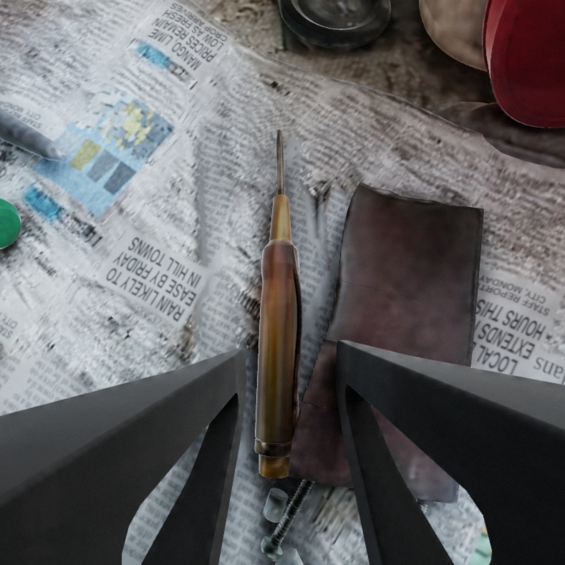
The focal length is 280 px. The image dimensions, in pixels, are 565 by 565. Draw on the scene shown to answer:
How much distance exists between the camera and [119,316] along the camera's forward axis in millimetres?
103

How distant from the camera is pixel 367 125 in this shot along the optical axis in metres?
0.129

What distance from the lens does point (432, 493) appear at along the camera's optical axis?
76 mm

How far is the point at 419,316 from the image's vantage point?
89 millimetres

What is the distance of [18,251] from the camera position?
0.112m

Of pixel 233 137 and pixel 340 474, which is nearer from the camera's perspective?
pixel 340 474

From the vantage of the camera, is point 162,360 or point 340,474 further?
point 162,360

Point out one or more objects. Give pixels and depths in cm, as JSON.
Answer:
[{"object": "amber screwdriver", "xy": [275, 262], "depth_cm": 9.3}, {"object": "white plastic spacer", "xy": [273, 507], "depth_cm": 7.6}]

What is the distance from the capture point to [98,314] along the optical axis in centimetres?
10.3

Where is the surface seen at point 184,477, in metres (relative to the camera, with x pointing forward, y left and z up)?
(0.085, 0.032, -0.064)

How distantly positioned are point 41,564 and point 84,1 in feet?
0.729

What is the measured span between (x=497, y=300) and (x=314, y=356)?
0.235 feet

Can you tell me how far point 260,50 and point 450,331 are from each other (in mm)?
149

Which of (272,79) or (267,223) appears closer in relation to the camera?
(267,223)

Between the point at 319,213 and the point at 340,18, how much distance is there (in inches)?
4.00

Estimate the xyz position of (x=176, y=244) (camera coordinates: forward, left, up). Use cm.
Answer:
(11.2, 4.1, 1.4)

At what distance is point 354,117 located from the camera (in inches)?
5.12

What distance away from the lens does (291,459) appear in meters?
0.074
